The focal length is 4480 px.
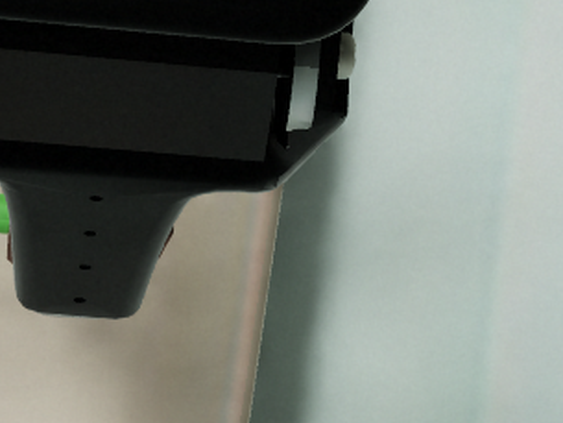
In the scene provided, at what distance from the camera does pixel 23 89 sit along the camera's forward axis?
1.481ft

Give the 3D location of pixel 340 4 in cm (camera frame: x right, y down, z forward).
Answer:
(0.6, -2.0, 44.1)

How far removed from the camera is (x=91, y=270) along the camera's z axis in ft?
1.624

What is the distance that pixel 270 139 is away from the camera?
1.532 feet

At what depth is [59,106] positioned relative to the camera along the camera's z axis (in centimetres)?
45.4

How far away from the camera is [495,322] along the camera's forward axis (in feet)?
1.897

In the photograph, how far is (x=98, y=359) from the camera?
21.81 inches

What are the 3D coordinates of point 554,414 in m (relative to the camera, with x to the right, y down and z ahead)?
(0.035, 0.026, 0.573)

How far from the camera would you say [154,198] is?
0.475 m

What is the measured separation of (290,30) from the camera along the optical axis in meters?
0.440

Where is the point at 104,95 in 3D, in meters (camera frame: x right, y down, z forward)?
(-0.018, -0.012, 0.452)

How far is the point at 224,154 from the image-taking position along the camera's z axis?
46.2cm
